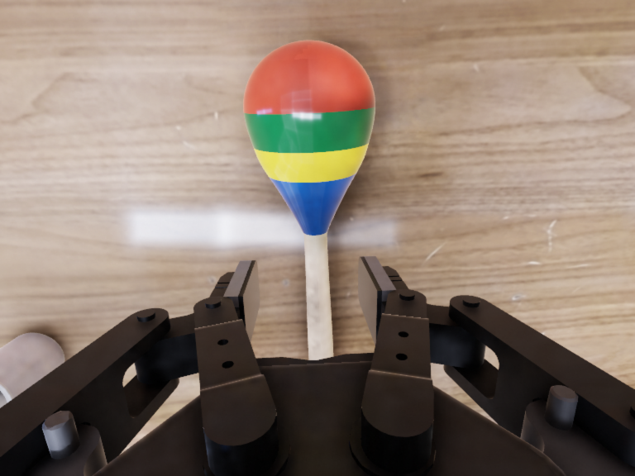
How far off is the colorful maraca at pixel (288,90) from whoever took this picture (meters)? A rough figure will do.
0.14 m.
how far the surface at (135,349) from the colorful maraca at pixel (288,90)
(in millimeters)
106 mm.
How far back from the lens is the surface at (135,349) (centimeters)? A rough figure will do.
10 cm.
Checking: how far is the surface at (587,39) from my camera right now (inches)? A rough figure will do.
8 in.
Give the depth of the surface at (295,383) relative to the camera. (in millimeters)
81 mm.
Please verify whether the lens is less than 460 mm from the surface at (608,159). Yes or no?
Yes.
